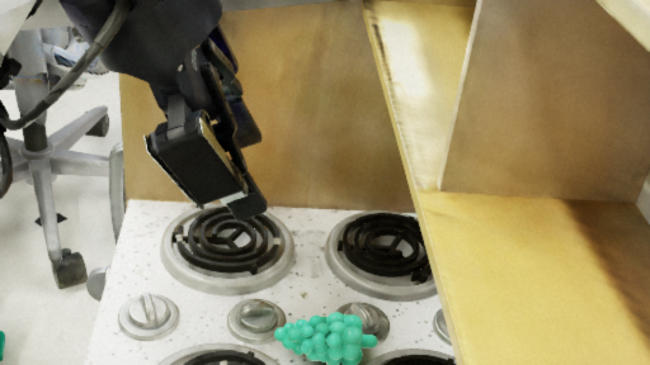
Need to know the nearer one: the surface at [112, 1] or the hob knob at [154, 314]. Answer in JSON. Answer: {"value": "surface at [112, 1]"}
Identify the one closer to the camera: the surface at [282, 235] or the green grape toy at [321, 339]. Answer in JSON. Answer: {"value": "green grape toy at [321, 339]"}
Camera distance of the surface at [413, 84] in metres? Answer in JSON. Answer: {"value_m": 0.544}
